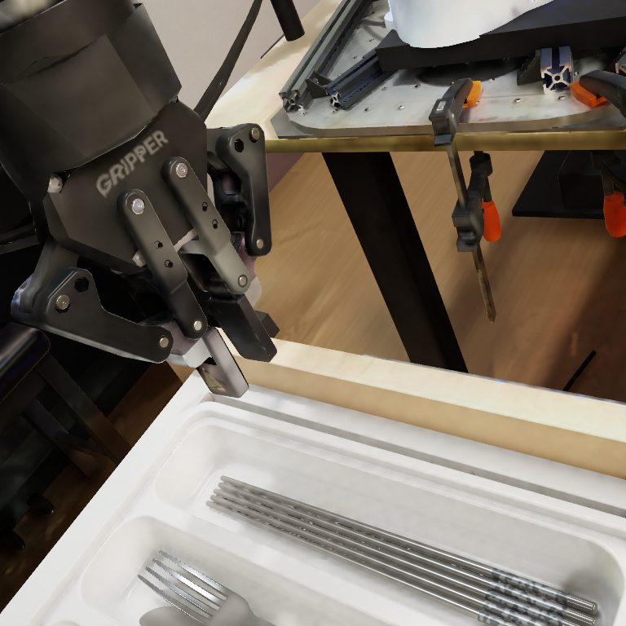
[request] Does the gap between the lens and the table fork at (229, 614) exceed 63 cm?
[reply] No.
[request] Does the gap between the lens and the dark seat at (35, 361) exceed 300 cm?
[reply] No.
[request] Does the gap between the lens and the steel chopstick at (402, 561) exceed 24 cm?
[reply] Yes.
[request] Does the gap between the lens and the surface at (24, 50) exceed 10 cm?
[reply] Yes.
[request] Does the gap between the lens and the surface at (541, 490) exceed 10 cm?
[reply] Yes.
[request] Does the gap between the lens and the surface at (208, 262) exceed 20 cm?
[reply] Yes.
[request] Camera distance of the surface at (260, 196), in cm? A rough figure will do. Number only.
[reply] 33
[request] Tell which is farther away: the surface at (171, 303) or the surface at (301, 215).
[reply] surface at (301, 215)
